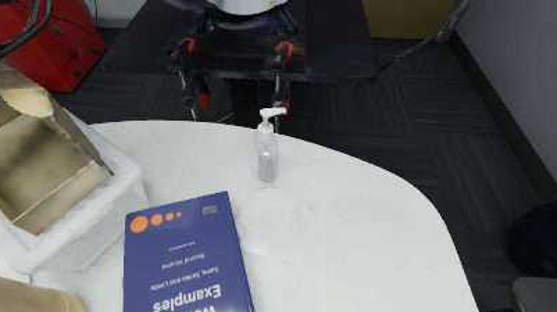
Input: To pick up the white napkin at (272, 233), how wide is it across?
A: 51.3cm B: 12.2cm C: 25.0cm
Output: B
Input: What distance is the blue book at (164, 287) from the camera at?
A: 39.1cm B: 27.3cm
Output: A
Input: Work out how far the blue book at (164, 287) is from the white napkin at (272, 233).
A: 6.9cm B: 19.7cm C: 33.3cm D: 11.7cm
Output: B
